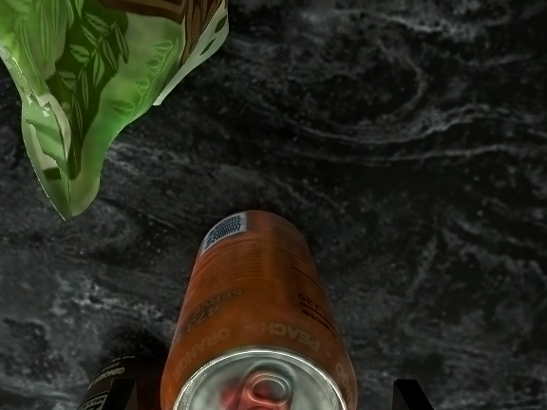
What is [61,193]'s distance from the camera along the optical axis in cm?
11.3

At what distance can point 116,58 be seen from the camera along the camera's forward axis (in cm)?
15.0

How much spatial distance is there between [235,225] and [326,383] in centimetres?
12.1

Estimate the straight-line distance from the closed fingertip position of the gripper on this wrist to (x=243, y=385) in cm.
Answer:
3.2

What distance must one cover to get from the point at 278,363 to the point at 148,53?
0.343 ft

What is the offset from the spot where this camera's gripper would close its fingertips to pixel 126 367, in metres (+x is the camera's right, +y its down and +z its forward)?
(-0.081, 0.030, 0.109)

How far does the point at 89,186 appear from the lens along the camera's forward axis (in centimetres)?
13.1

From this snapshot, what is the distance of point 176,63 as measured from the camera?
7.78 inches

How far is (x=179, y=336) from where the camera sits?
174 millimetres

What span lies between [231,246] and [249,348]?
0.285 ft

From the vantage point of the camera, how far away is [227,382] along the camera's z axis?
156 millimetres

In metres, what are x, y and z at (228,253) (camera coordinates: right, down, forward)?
(-0.020, 0.021, 0.224)

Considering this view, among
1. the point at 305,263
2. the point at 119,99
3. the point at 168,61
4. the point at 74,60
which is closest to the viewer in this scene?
the point at 74,60

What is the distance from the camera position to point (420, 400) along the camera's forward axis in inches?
6.36

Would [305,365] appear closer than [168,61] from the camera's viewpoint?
Yes

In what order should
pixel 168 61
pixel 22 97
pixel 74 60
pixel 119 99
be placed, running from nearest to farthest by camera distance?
1. pixel 22 97
2. pixel 74 60
3. pixel 119 99
4. pixel 168 61

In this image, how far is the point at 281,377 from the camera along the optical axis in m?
0.156

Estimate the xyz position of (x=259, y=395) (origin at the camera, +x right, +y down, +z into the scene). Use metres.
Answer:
(-0.004, 0.058, 0.158)

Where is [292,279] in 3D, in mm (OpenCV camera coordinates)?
(7, 28, 197)

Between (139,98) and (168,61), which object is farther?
(168,61)

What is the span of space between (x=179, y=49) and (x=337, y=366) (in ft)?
0.401

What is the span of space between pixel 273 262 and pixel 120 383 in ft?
0.243

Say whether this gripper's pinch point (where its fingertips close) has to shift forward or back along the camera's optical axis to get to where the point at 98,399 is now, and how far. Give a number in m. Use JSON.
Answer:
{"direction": "forward", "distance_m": 0.081}

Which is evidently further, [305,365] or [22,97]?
[305,365]

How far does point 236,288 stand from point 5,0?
117mm

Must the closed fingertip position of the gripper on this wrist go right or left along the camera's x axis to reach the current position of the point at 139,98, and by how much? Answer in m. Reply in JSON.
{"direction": "left", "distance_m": 0.038}

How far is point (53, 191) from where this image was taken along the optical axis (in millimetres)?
112
